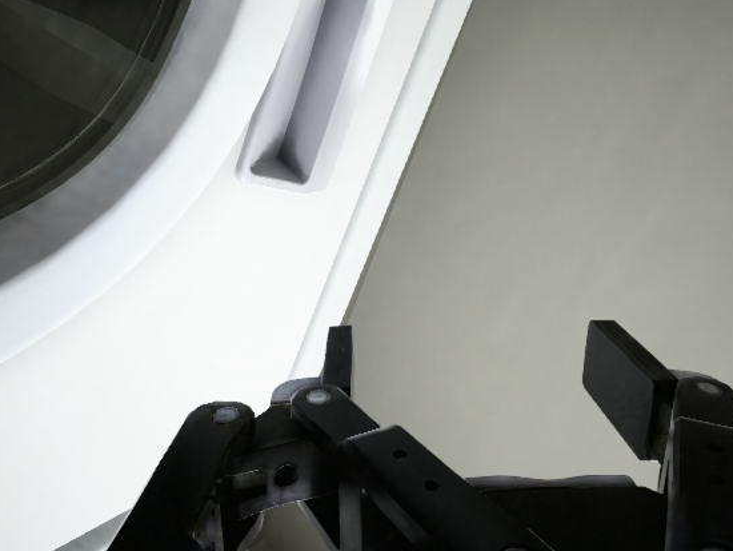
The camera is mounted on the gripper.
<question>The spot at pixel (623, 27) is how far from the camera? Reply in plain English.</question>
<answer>From the lens, the spot at pixel (623, 27) is about 766 millimeters away.</answer>
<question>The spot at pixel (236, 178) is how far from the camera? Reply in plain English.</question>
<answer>From the lens, the spot at pixel (236, 178) is about 221 millimeters away.</answer>
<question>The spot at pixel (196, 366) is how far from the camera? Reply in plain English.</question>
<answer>From the lens, the spot at pixel (196, 366) is about 259 millimeters away.</answer>
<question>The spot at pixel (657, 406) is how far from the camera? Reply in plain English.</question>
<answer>From the lens, the spot at pixel (657, 406) is about 129 millimeters away.</answer>
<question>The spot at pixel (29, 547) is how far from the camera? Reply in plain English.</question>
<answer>From the lens, the spot at pixel (29, 547) is about 219 millimeters away.</answer>
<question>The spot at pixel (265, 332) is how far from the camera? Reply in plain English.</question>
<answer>From the lens, the spot at pixel (265, 332) is about 300 millimeters away.</answer>
